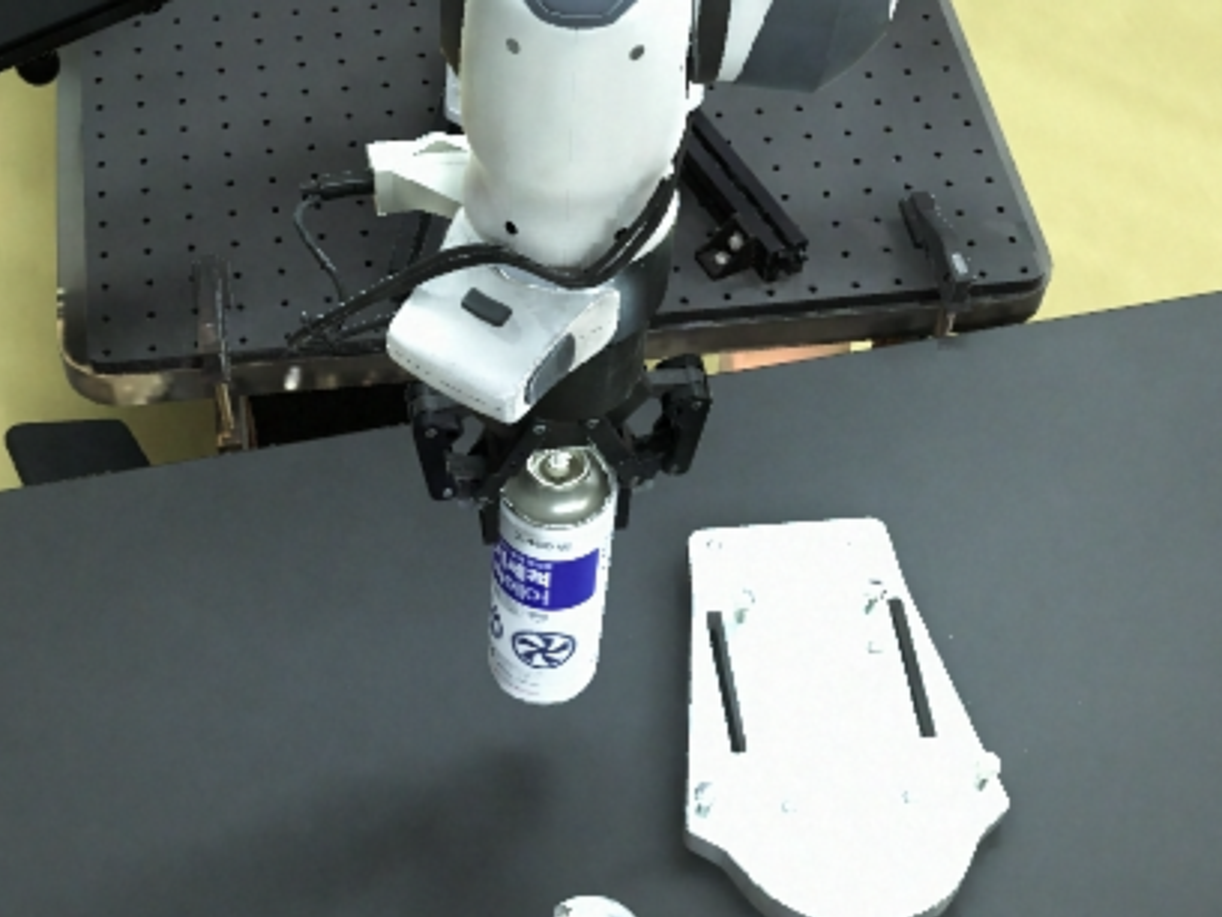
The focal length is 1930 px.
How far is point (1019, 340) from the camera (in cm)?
132.8
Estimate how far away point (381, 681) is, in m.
1.17
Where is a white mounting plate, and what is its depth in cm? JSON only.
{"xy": [861, 774], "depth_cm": 111.3}
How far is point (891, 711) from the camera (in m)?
1.14
